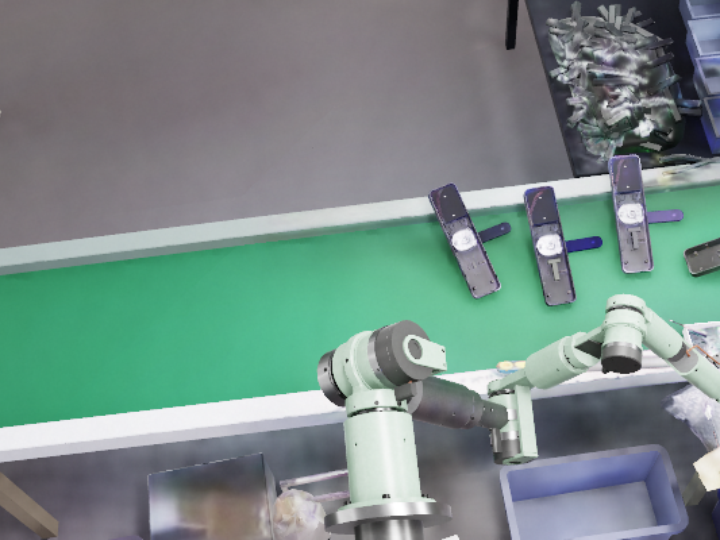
line length the surface at (x=719, y=132) to the surface at (x=320, y=249): 0.92 m
the surface at (x=524, y=371) z distance from camera: 1.48 m
the surface at (x=719, y=132) z-depth: 2.03 m
the surface at (x=709, y=61) camera distance: 2.09 m
camera-to-surface at (x=569, y=114) distance: 2.11 m
